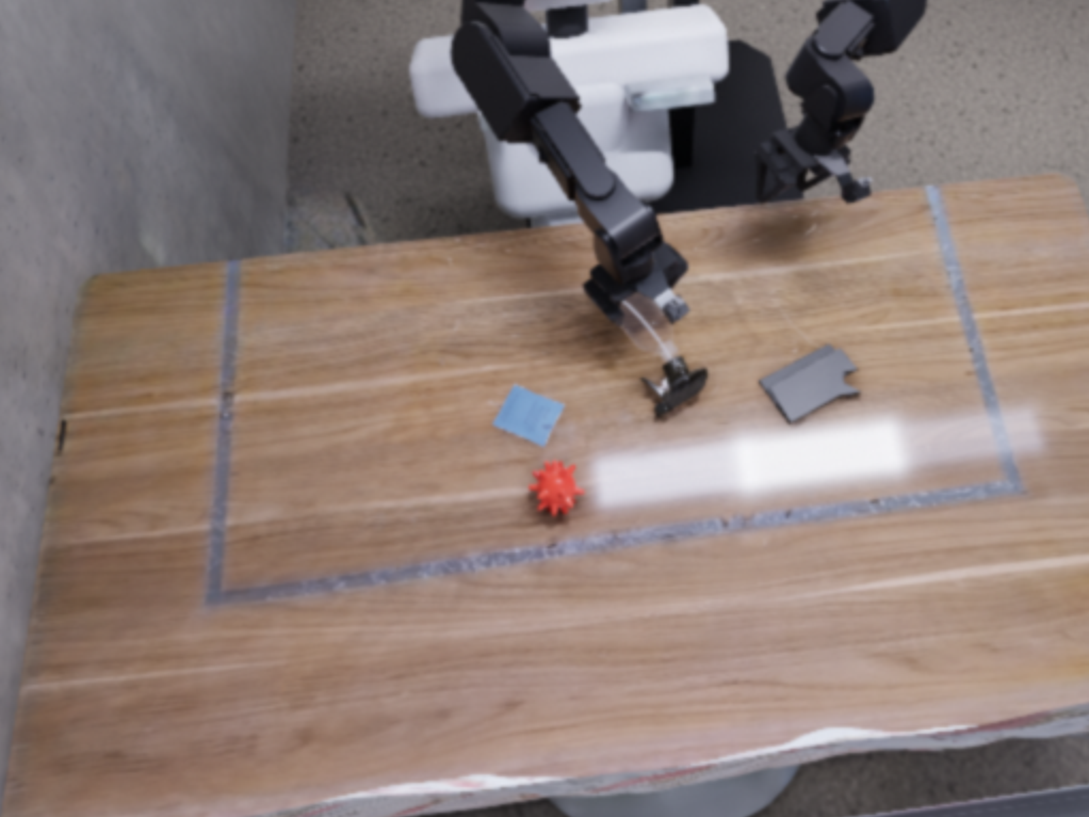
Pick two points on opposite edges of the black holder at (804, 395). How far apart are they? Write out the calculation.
Physical span ≈ 12.2 cm
Opposite edges: (773, 404), (852, 364)
Span in the image = √((852 − 773)² + (404 − 364)²) = 89 px
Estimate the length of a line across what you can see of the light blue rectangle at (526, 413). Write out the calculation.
Physical span ≈ 7.6 cm
Opposite edges: (503, 403), (553, 425)
Span in the image = √((553 − 503)² + (425 − 403)²) = 55 px
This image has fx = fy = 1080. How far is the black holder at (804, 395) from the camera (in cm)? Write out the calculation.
Depth = focal length × physical span / span in the image = 1080 × 12.2 / 89 = 148.0 cm
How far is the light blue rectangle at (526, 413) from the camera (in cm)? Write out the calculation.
Depth = focal length × physical span / span in the image = 1080 × 7.6 / 55 = 149.2 cm
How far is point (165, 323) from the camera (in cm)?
154.6
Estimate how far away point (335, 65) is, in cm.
287.3
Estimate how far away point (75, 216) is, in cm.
159.9
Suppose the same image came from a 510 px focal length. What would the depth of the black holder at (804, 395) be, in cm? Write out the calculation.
Depth = focal length × physical span / span in the image = 510 × 12.2 / 89 = 69.9 cm
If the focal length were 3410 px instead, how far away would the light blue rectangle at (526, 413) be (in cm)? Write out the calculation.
Depth = focal length × physical span / span in the image = 3410 × 7.6 / 55 = 471.2 cm
